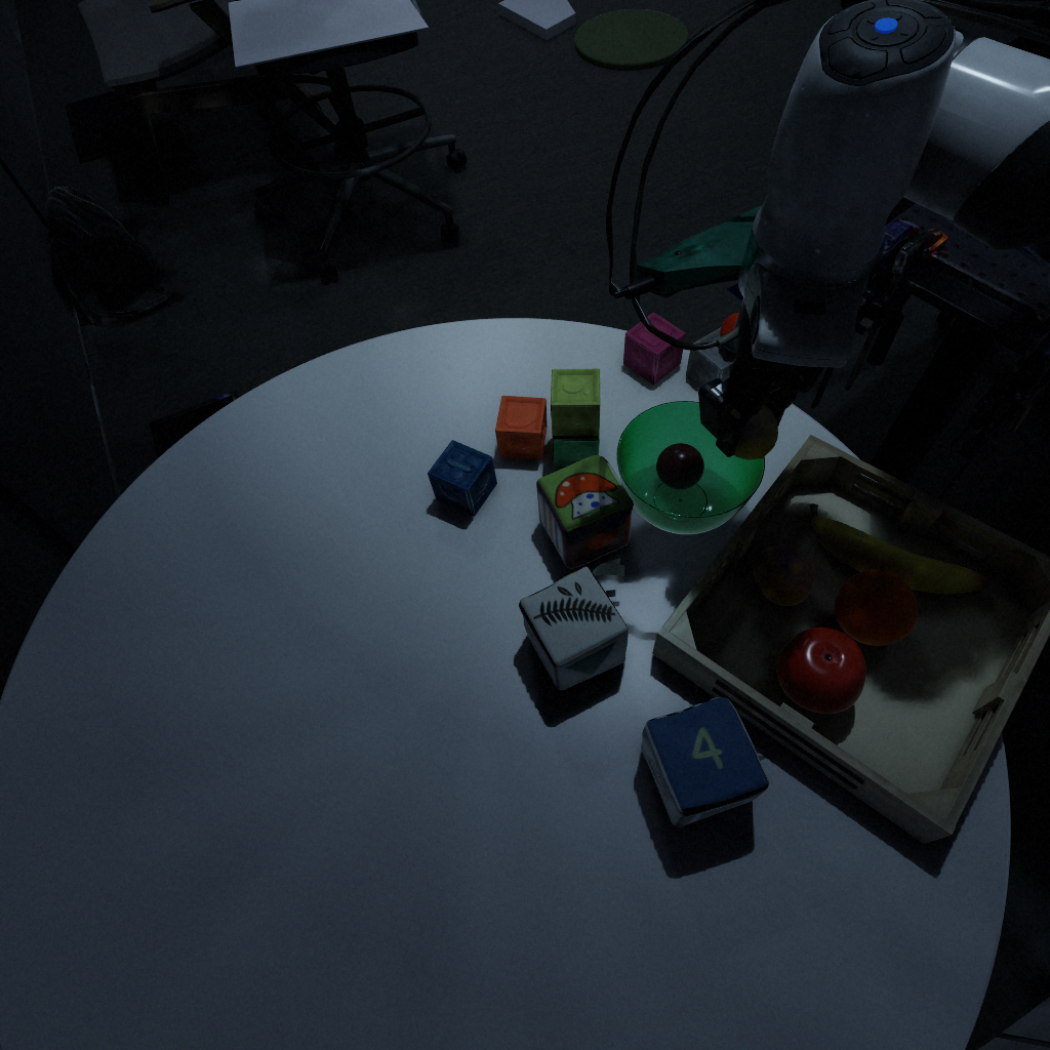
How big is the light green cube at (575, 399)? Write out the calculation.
Physical span ≈ 7.3 cm
Edge pixels: (575, 369), (575, 435)
Span in the image = 435 − 369 = 66 px
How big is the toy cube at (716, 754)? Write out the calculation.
Physical span ≈ 9.0 cm
Edge pixels: (654, 777), (751, 742)
Span in the image = √((751 − 654)² + (777 − 742)²) = 103 px
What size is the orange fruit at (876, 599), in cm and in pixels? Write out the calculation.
Physical span ≈ 7.2 cm
Edge pixels: (876, 569), (876, 645)
Span in the image = 645 − 569 = 76 px
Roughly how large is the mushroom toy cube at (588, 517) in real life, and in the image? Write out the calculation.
Physical span ≈ 10.7 cm
Edge pixels: (565, 467), (606, 554)
Span in the image = √((606 − 565)² + (554 − 467)²) = 96 px
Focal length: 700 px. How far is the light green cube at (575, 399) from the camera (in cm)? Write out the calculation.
Depth = focal length × physical span / span in the image = 700 × 7.3 / 66 = 77.4 cm
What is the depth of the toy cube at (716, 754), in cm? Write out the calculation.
Depth = focal length × physical span / span in the image = 700 × 9.0 / 103 = 61.2 cm
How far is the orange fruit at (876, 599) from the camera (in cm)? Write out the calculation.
Depth = focal length × physical span / span in the image = 700 × 7.2 / 76 = 66.3 cm
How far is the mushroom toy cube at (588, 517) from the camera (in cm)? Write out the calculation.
Depth = focal length × physical span / span in the image = 700 × 10.7 / 96 = 78.0 cm
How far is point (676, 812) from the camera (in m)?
0.58
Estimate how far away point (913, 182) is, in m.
0.47
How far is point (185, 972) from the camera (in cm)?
59.4
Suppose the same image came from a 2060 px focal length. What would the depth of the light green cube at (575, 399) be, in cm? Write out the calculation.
Depth = focal length × physical span / span in the image = 2060 × 7.3 / 66 = 227.8 cm
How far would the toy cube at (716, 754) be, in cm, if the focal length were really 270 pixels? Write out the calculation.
Depth = focal length × physical span / span in the image = 270 × 9.0 / 103 = 23.6 cm
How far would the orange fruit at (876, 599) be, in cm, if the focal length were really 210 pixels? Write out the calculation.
Depth = focal length × physical span / span in the image = 210 × 7.2 / 76 = 19.9 cm
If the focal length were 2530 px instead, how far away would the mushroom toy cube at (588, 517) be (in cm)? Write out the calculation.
Depth = focal length × physical span / span in the image = 2530 × 10.7 / 96 = 282.0 cm
